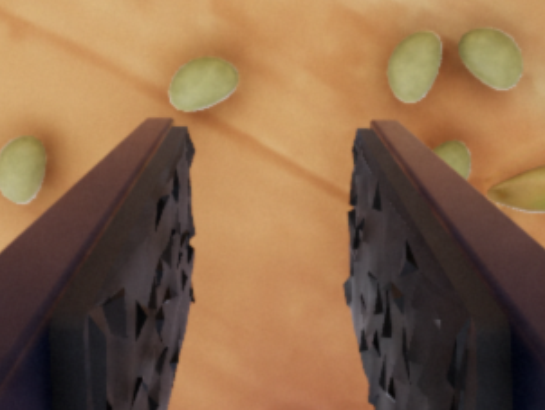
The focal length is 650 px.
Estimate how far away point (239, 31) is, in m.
0.13
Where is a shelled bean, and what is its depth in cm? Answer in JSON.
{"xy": [15, 183], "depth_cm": 12.6}
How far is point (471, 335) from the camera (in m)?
0.04
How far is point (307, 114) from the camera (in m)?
0.13
